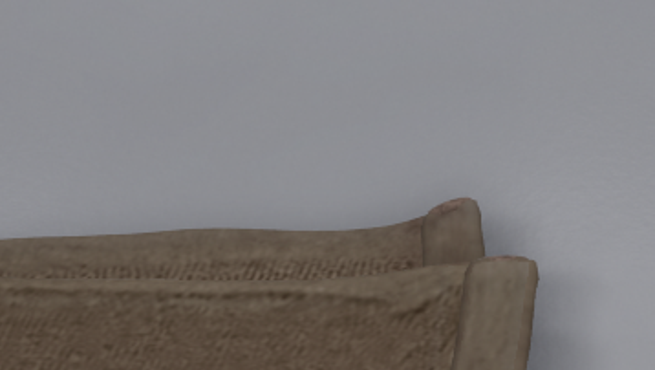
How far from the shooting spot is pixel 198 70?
38.7 cm

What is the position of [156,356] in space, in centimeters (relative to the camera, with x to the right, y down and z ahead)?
(-4.0, 4.0, 30.3)

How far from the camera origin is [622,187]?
0.337 m

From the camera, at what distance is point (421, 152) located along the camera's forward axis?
354mm

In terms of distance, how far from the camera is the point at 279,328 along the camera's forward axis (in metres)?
0.303

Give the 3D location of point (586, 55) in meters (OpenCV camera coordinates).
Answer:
(0.076, -0.038, 0.375)

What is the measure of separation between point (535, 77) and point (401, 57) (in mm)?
40

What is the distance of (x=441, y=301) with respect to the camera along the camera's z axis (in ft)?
0.978

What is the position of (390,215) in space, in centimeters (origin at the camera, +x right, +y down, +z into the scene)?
(1.7, 0.8, 33.9)

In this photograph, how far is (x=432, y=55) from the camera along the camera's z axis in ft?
1.251

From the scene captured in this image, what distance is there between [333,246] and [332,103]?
60mm

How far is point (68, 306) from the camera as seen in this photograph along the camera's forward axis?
31.8cm

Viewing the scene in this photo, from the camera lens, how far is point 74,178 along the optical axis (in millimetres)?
361

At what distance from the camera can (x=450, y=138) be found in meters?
0.357
